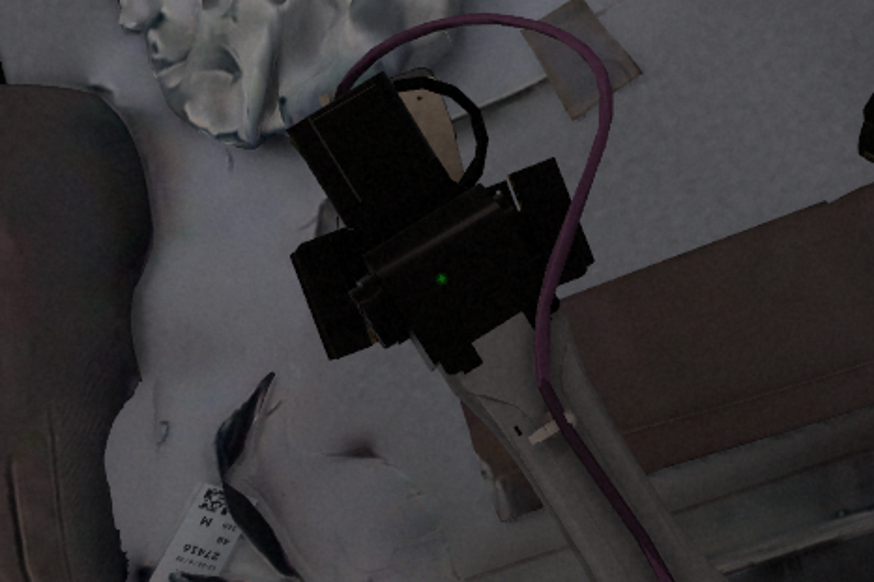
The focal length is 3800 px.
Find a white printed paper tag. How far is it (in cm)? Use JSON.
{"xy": [214, 539], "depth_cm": 233.1}
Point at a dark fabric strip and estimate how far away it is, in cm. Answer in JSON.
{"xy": [266, 547], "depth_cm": 232.4}
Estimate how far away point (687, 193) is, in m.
2.405
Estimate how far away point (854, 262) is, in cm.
236.9
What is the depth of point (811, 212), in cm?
238.8
